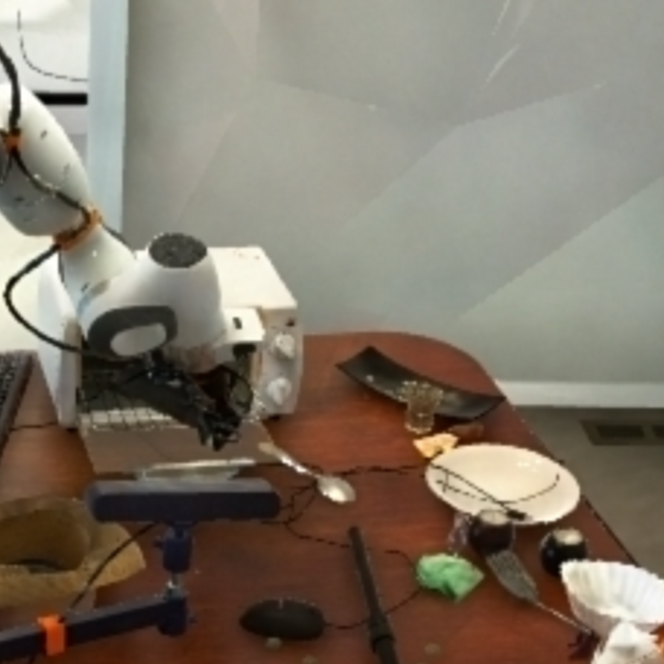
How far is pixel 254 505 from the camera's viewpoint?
1.578 m

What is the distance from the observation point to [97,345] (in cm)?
215.1

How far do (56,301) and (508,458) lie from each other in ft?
2.326

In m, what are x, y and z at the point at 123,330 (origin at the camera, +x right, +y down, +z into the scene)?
(-0.250, -0.002, 2.133)

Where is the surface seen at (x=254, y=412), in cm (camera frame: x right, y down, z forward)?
(-11.7, 12.1, 269.7)

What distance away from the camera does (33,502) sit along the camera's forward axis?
2282 millimetres

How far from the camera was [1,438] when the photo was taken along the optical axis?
2.579 metres

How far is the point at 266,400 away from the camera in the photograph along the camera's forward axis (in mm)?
2699

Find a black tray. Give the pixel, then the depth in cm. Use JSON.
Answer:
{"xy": [385, 380], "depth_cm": 286.2}

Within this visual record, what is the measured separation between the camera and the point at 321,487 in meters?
2.556

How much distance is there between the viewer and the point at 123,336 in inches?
84.34

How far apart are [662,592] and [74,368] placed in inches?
35.11

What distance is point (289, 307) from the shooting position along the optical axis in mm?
2640

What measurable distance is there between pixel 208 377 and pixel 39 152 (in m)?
0.444
